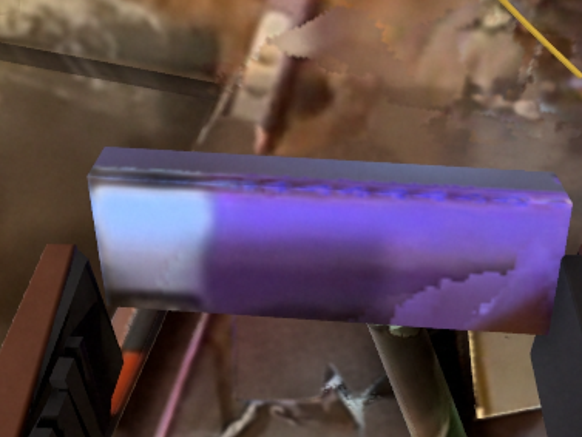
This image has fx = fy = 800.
> What's the depth to the purple rectangular block at (382, 264)? No need to be exact.
About 12 centimeters.
> I'm checking: the spot at (264, 294) further than 20 centimeters from the camera?
no
> Tell me how far it is between the spot at (294, 182) and the purple rectangular block at (382, 264). No need to be exact.
2 centimeters
